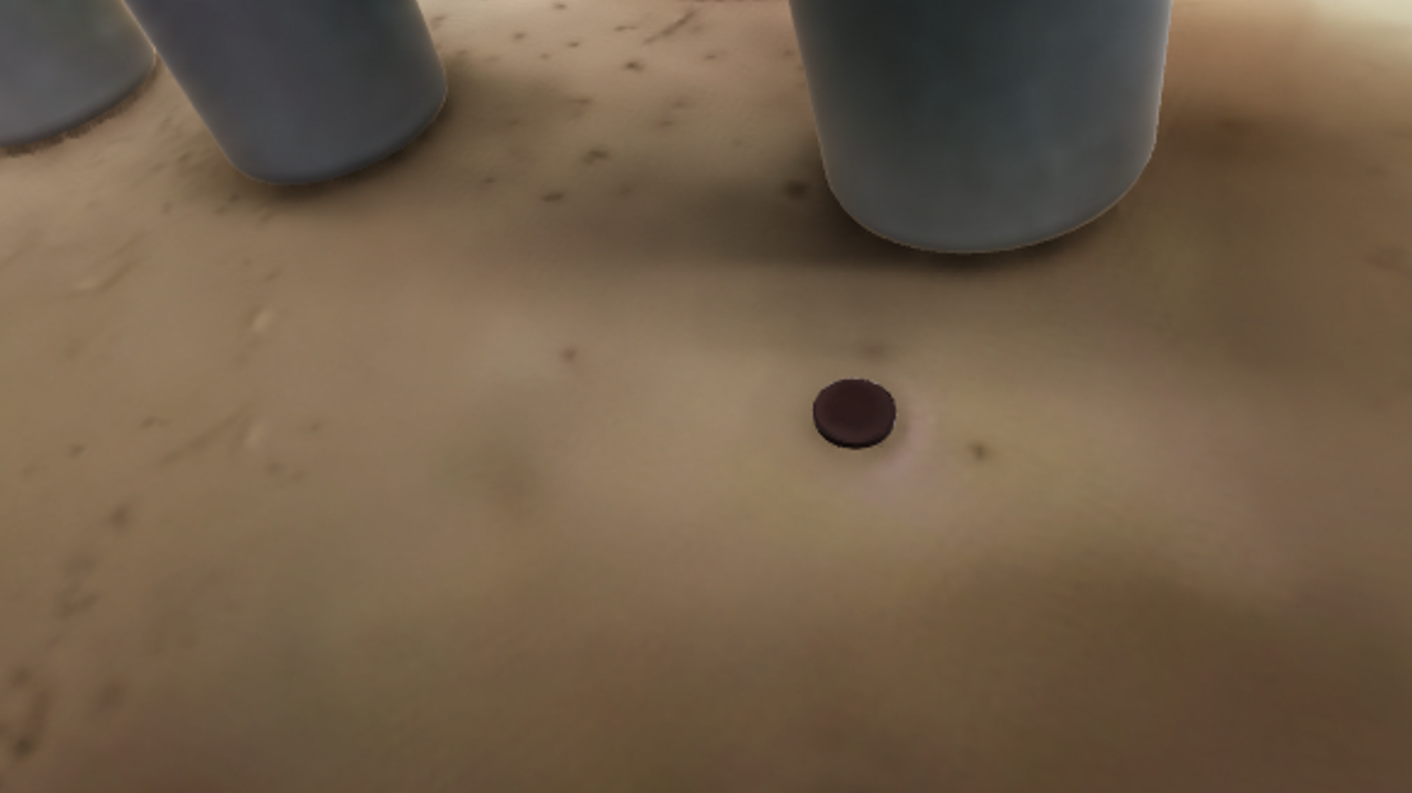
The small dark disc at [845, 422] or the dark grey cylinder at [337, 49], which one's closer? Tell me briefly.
The small dark disc, I think.
